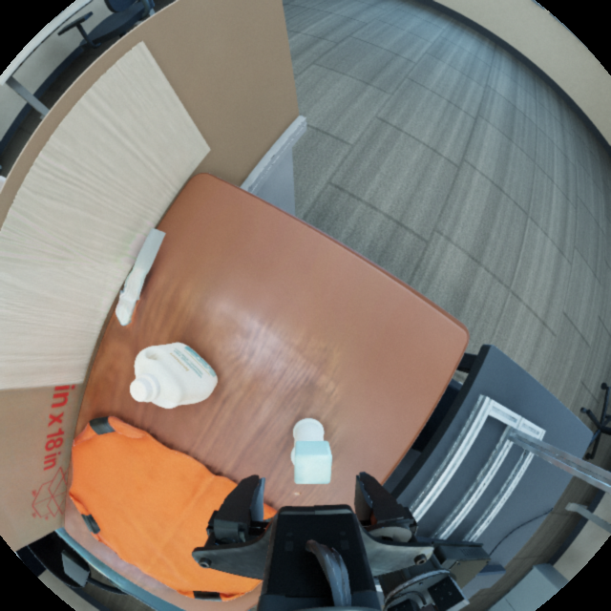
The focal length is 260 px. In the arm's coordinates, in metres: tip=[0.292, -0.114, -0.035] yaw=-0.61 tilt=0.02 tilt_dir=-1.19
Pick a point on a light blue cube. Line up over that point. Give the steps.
Light blue cube: pixel (319, 461)
Going straight down, the gripper lands at: (309, 471)
Offset right in the picture ~ 0.006 m
Offset up in the picture ~ 0.008 m
Picture right, in the arm's axes = (cos(yaw), sin(yaw)) = (cos(-0.61), sin(-0.61)) = (0.820, -0.573)
Picture up, in the arm's axes = (-sin(yaw), cos(yaw)) = (0.573, 0.820)
Move = offset right * picture right + offset up * picture up = 0.006 * (0.820, -0.573) + 0.008 * (0.573, 0.820) = (0.010, 0.003) m
New position = tip + move = (0.292, -0.114) + (0.010, 0.003) = (0.302, -0.111) m
Length of the move = sqrt(0.010**2 + 0.003**2) = 0.010 m
Lined up already (within 0.02 m)? 0.010 < 0.02, so yes
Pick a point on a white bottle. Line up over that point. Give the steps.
White bottle: pixel (180, 374)
Going straight down, the gripper lands at: (309, 471)
Offset right in the picture ~ -0.093 m
Offset up in the picture ~ 0.062 m
Picture right, in the arm's axes = (cos(yaw), sin(yaw)) = (cos(-0.61), sin(-0.61)) = (0.820, -0.573)
Picture up, in the arm's axes = (-sin(yaw), cos(yaw)) = (0.573, 0.820)
Move = offset right * picture right + offset up * picture up = -0.093 * (0.820, -0.573) + 0.062 * (0.573, 0.820) = (-0.041, 0.104) m
New position = tip + move = (0.292, -0.114) + (-0.041, 0.104) = (0.251, -0.010) m
Length of the move = sqrt((-0.041)**2 + 0.104**2) = 0.112 m
Lined up already (within 0.02 m)? 0.112 >= 0.02, so no
